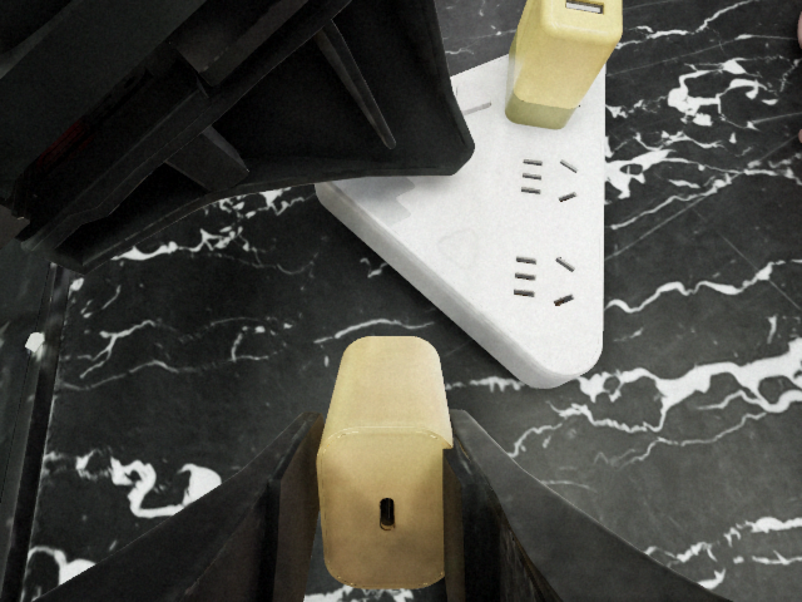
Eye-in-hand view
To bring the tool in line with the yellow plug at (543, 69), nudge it right.
